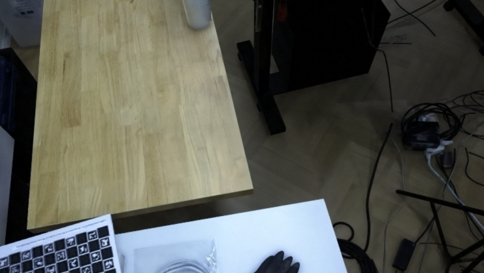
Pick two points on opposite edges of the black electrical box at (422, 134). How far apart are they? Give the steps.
True size ≈ 16.1 cm
Edge pixels: (414, 121), (434, 154)
Size in pixels = √((434 - 414)² + (154 - 121)²) = 39 px
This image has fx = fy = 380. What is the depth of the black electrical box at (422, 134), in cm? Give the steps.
Distance = focal length × true size / size in pixels = 380 × 16.1 / 39 = 156.9 cm
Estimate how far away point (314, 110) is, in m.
1.777
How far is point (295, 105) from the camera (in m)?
1.797
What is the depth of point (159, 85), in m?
1.025
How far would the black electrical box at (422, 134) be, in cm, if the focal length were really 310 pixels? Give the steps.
Distance = focal length × true size / size in pixels = 310 × 16.1 / 39 = 128.0 cm
